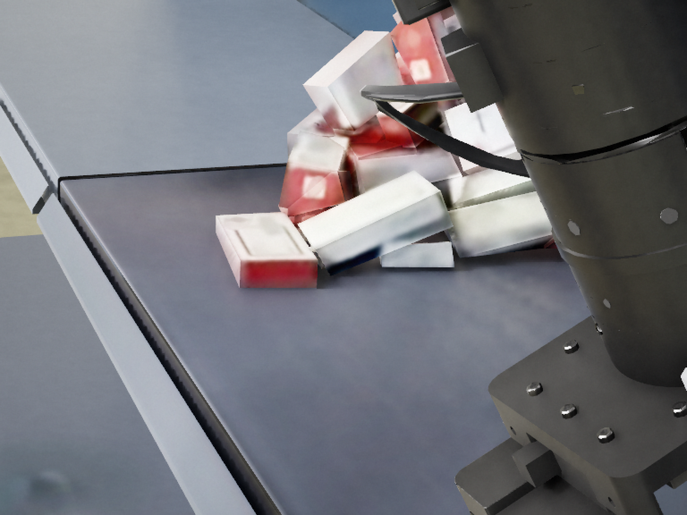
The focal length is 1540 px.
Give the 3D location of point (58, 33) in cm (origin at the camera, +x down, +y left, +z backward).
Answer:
(-16.7, 21.3, -114.6)

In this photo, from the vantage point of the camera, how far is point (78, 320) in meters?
1.603

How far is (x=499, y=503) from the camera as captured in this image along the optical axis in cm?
34.9

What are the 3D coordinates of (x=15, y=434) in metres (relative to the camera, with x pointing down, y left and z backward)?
(0.158, 0.292, -1.370)

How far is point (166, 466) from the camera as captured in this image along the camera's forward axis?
52.62 inches

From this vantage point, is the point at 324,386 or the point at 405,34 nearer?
the point at 324,386

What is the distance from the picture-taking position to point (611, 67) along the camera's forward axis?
292 millimetres

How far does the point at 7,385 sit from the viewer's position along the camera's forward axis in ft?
4.779

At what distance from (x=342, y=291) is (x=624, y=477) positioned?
0.428 meters

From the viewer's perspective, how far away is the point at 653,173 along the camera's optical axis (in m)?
0.299

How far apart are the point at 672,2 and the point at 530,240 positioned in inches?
19.26

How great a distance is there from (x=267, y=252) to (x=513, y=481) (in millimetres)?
390

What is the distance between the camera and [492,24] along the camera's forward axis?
0.979 ft

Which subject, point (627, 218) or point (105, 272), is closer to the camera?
point (627, 218)

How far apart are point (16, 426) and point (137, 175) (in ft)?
1.903

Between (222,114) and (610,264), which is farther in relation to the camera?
(222,114)

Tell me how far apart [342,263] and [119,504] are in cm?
59.7

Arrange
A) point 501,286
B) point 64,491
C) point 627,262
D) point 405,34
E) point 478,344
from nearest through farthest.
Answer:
point 627,262 < point 478,344 < point 501,286 < point 405,34 < point 64,491

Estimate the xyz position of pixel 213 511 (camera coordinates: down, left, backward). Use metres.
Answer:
(0.094, 0.048, -0.568)

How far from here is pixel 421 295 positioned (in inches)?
28.75

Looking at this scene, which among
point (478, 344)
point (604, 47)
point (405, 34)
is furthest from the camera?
point (405, 34)

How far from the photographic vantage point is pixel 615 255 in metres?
0.313

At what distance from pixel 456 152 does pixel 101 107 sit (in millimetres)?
643
